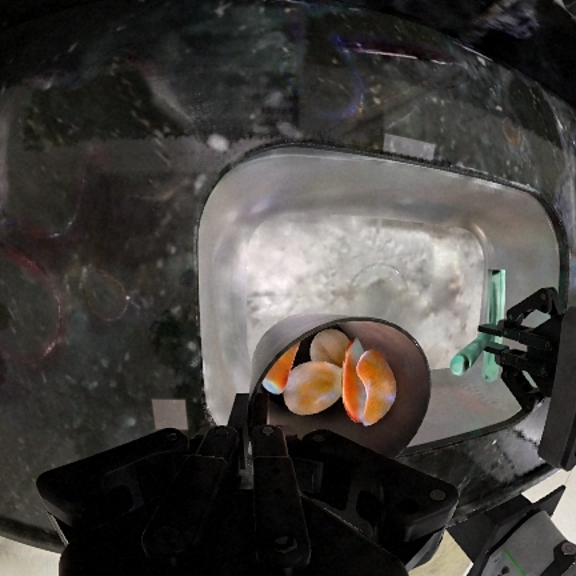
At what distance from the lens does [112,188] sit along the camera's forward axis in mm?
215

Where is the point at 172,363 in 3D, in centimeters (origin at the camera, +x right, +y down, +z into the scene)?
(-9.1, 5.9, 23.7)

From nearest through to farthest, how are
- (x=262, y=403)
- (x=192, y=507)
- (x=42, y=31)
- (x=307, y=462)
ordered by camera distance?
1. (x=192, y=507)
2. (x=307, y=462)
3. (x=262, y=403)
4. (x=42, y=31)

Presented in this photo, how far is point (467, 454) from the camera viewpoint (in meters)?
0.31

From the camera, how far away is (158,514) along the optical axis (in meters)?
0.06

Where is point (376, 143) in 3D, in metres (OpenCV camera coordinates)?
(0.077, -0.125, 0.250)

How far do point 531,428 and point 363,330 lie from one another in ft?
1.23

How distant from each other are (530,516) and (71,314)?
76.4cm

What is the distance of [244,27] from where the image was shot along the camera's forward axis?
21.9 cm

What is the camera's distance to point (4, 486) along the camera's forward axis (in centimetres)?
21.0

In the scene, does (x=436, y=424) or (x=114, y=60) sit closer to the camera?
(x=114, y=60)

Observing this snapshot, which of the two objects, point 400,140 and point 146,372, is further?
point 400,140

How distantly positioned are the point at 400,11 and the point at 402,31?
0.079ft

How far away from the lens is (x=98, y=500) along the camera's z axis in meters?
0.07

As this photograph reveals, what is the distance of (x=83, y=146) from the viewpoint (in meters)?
0.21

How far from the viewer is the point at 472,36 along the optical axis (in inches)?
9.56

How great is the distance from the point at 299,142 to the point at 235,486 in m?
0.24
